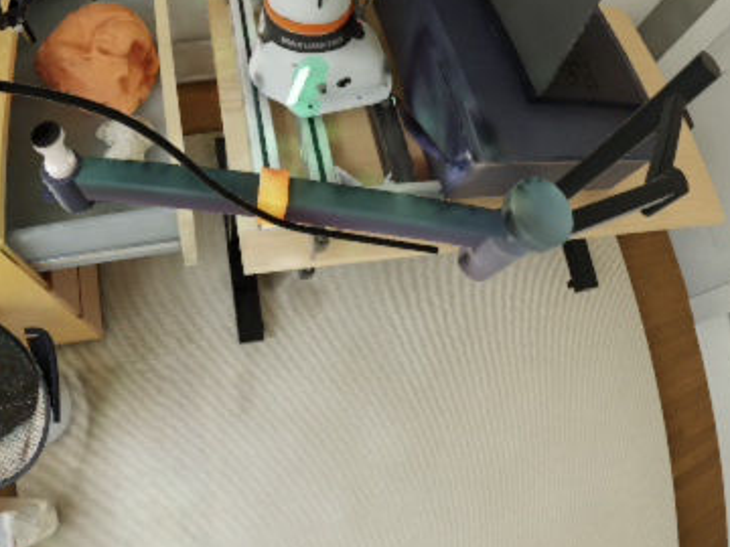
[request] How much further away from here is the surface at (112, 501) than the white block at pixel (19, 521)? No need to be exact.
[reply] 29 cm.
[request] Where along the depth axis is the surface at (366, 69), counting from the camera? No need to be exact.
[reply] 71 cm.
[request] Is the surface at (619, 529) nearer the camera than the surface at (572, 187) is? Yes or no?
[reply] No.
[request] The surface at (215, 205): less than 10 cm from camera? Yes or no?
[reply] No.
[request] How far away does the surface at (69, 351) sit from the point where this was shot? No need to be exact.
[reply] 120 cm.
[request] Guess how far the surface at (398, 501) is from the lens. No need to be exact.
[reply] 133 cm.
